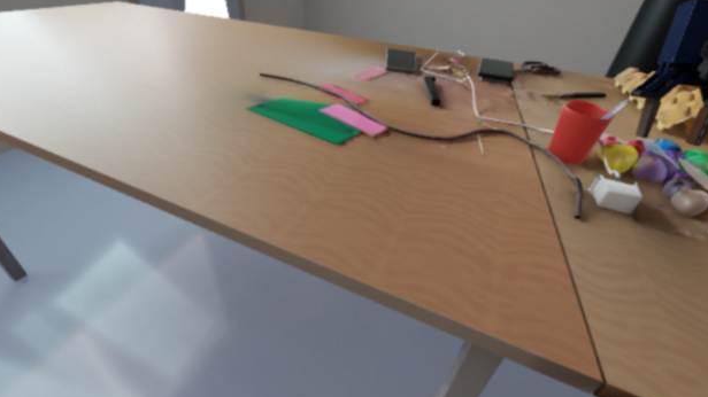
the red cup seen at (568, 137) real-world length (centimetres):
9
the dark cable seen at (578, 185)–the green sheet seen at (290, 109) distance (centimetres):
41
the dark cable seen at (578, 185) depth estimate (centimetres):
39
